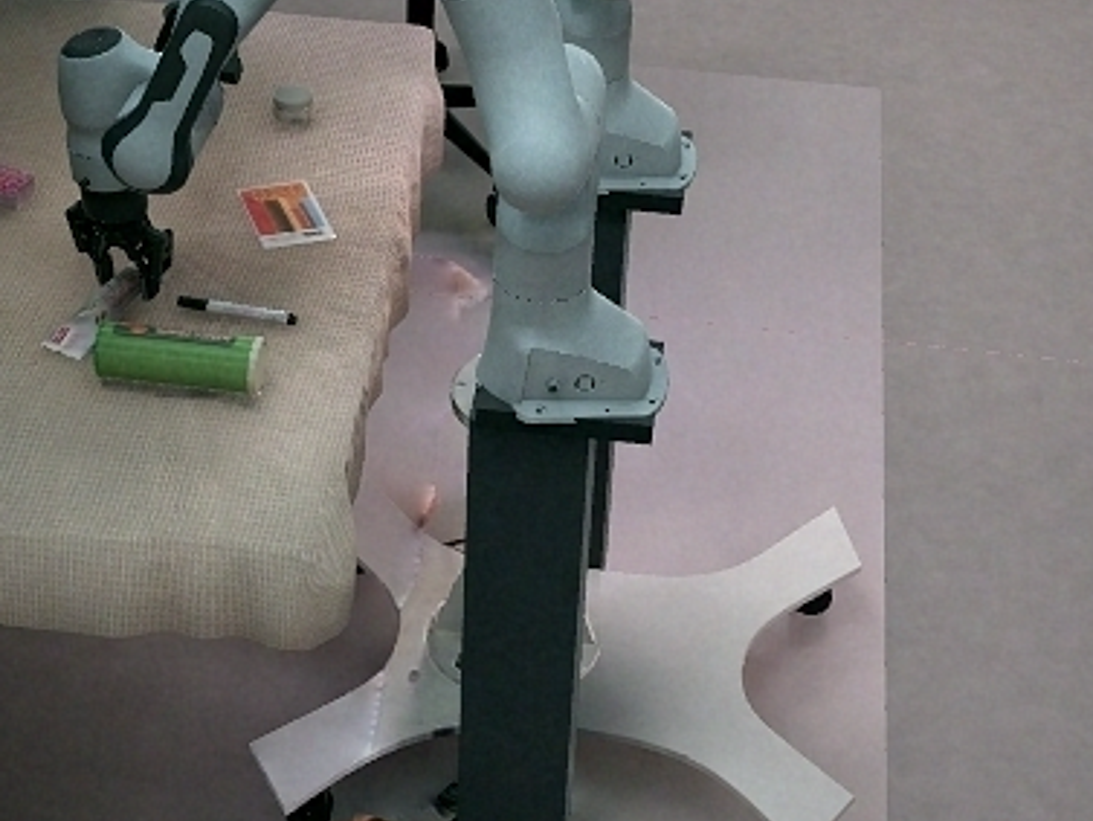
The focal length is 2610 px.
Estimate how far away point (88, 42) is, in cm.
288.9
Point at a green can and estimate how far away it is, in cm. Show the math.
Location: (195, 366)
Edges: (96, 348), (248, 365)
Size in the image = √((248 − 96)² + (365 − 348)²) = 153 px
Real size ≈ 17.4 cm
Distance = focal length × real size / size in the image = 2610 × 17.4 / 153 = 296.8 cm
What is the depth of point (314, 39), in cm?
368.5
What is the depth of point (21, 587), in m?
2.824
